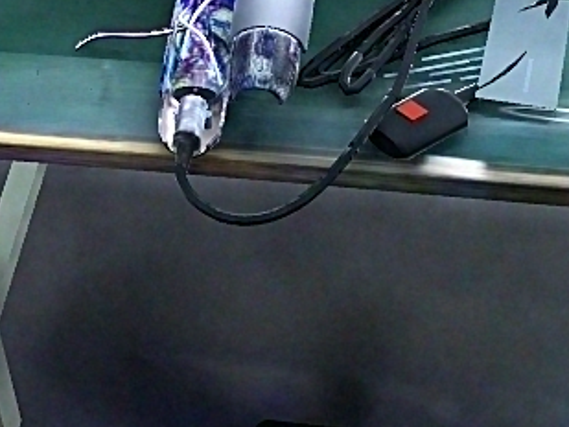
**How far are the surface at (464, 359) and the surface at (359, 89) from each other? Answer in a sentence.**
That's roughly 0.82 m.

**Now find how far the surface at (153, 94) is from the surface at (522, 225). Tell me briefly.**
Close to 0.96 m.

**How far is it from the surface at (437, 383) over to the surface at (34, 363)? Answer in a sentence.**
It comes to 0.46 m.

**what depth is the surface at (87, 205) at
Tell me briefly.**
1.69 m or so.

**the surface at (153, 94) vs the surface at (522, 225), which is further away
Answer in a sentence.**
The surface at (522, 225) is the more distant one.

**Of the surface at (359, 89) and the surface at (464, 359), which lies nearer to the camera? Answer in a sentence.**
The surface at (359, 89) sits closer.

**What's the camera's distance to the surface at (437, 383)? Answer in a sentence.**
The surface at (437, 383) sits about 1.52 m away.

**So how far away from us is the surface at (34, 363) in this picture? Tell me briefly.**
Approximately 1.52 m.

